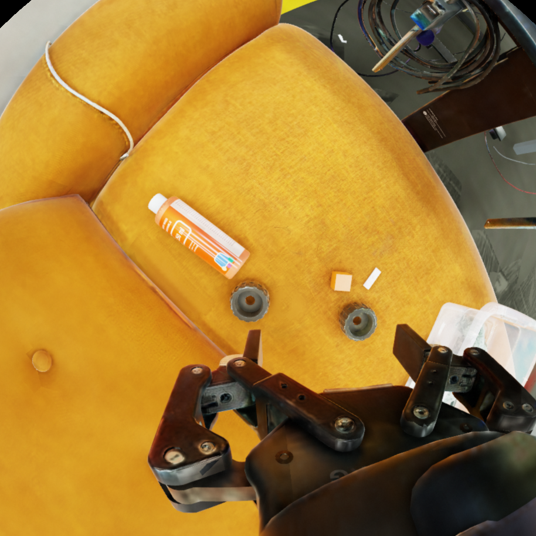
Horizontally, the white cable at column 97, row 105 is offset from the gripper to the left.
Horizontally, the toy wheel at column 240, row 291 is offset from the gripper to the left.
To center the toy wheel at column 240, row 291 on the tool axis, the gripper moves 3.4 inches to the left and 1.2 inches down.
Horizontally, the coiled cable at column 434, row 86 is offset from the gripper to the right.
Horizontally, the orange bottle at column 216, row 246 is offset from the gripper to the left.
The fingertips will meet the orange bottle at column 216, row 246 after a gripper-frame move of 4.5 inches to the left, 1.5 inches up and 7.4 inches forward.
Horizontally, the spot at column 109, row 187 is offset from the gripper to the left.
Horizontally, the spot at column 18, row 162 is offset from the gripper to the left.
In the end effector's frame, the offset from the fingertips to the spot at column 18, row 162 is 15.5 inches to the left, 7.6 inches up and 3.5 inches forward.
